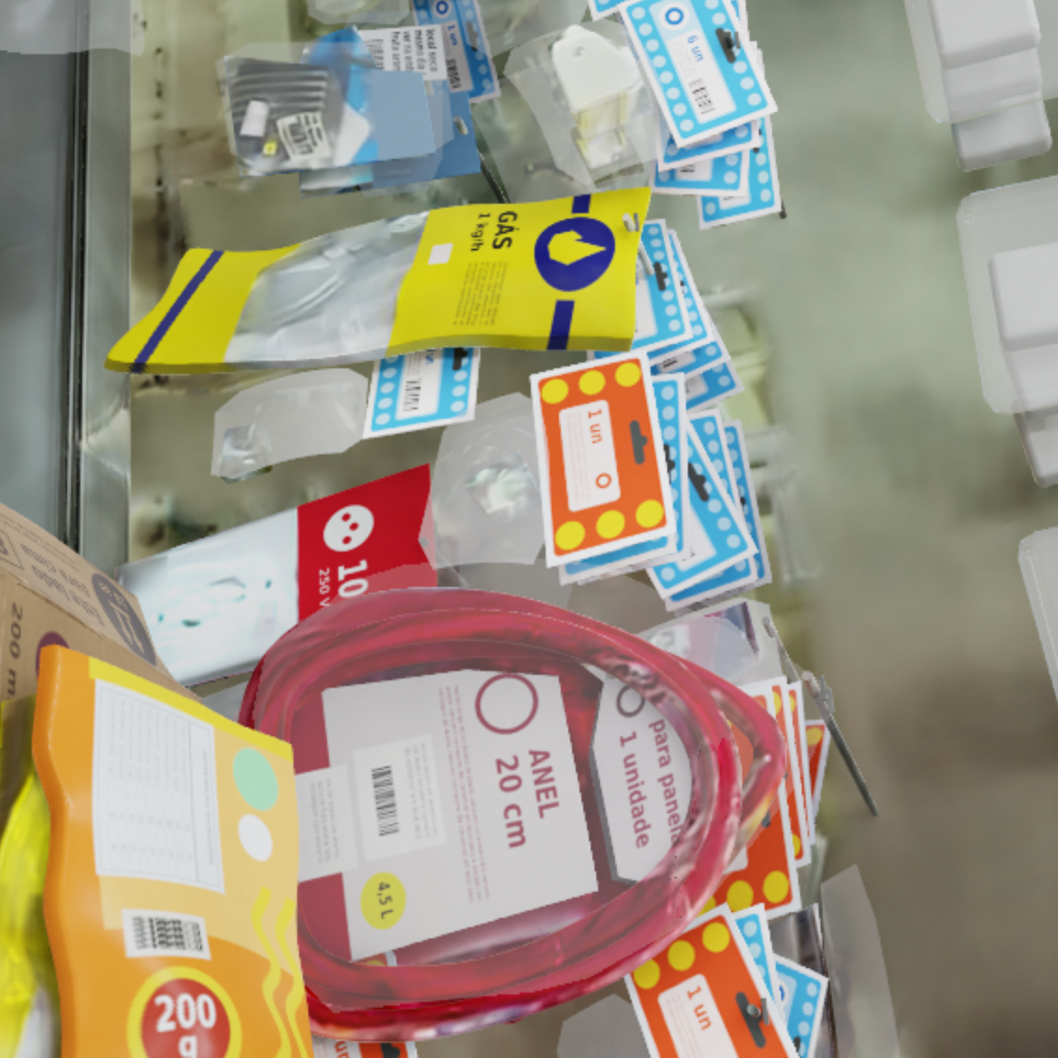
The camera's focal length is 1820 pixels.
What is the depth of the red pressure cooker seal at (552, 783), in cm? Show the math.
Physical size: about 17.5 cm
Opposite edges: (500, 561), (601, 988)
Size in pixels = sqrt((601 - 500)^2 + (988 - 561)^2) = 439 px
Depth = focal length * physical size / size in pixels = 1820 * 17.5 / 439 = 72.6 cm
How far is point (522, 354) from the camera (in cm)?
102.4
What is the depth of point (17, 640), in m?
0.653
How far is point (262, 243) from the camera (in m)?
1.119
